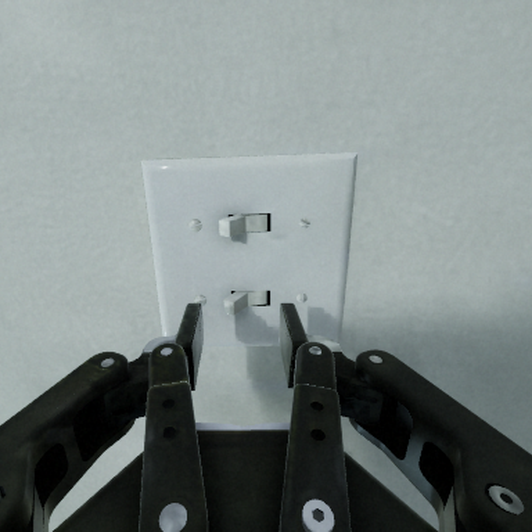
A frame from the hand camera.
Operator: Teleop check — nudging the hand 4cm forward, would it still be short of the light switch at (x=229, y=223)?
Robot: No
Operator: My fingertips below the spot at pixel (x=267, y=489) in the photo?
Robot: No
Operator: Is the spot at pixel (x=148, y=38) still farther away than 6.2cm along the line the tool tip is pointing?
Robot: No
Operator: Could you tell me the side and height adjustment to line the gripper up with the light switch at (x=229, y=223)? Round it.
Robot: Left: 1cm and up: 4cm
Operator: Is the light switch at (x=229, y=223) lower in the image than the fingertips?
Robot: No
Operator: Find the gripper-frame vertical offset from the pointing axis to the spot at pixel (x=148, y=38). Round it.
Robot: Up: 13cm
